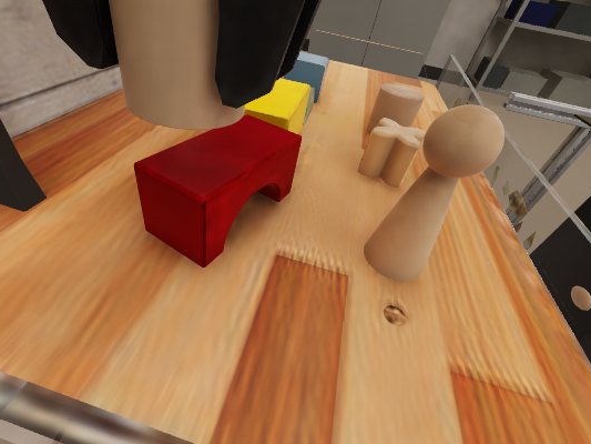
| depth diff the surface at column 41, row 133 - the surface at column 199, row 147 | 40 millimeters |
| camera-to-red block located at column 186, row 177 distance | 90 millimeters |
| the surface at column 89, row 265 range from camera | 94 millimeters |
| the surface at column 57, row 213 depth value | 107 millimeters |
